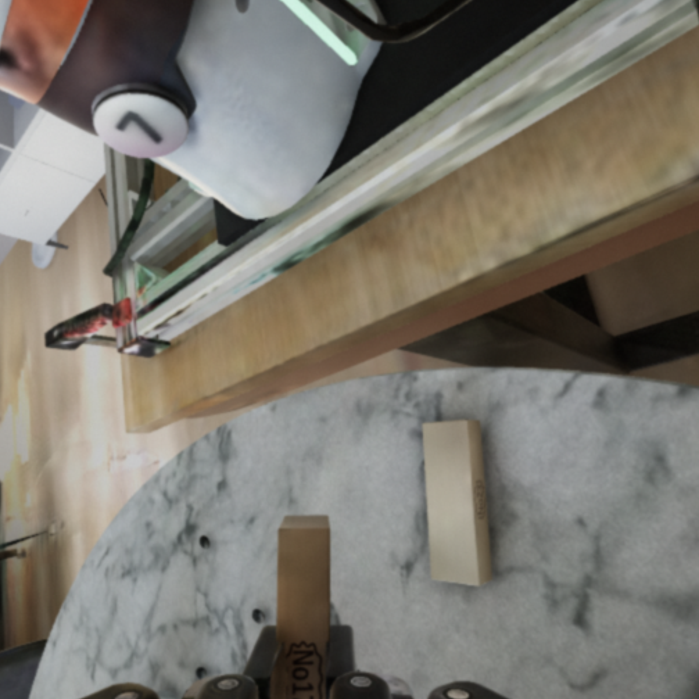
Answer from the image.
Looking at this photo, what's the depth of the point at (537, 660)? [centimeters]
Roughly 22 centimetres from the viewpoint.
Report the depth value at the point at (218, 547). [centimeters]
Its depth is about 37 centimetres.
Where along the depth axis is the point at (576, 506), counting from the camera? [centimeters]
I'd say 22 centimetres.
Distance between the point at (549, 615) and the point at (314, 466) please
[centimeters]
approx 15 centimetres
How do the point at (423, 580) and the point at (314, 466) compare, which is closer to the camera?
The point at (423, 580) is nearer the lens.
How far apart are the point at (218, 547) and the point at (537, 660) in real space, point to point? [centimeters]
~23 centimetres
